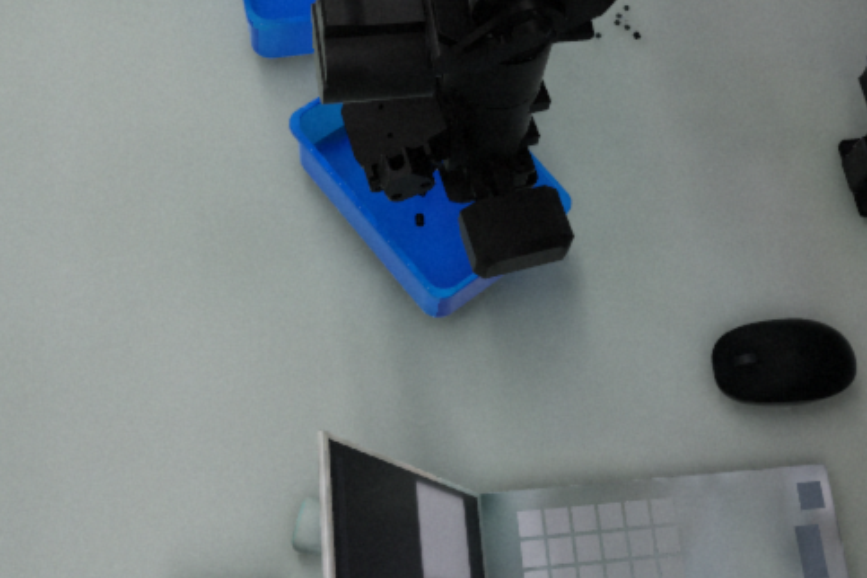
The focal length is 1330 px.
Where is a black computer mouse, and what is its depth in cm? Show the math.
Pixel: (815, 358)
Endpoints: (713, 362), (856, 362)
Span in pixels = 856 − 713 = 143 px
Physical span ≈ 9.8 cm
Distance from the camera = focal length × physical span ÷ span in pixels = 1330 × 9.8 ÷ 143 = 91.1 cm
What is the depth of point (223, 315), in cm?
89.0
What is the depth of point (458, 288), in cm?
86.6
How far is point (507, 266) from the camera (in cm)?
78.7
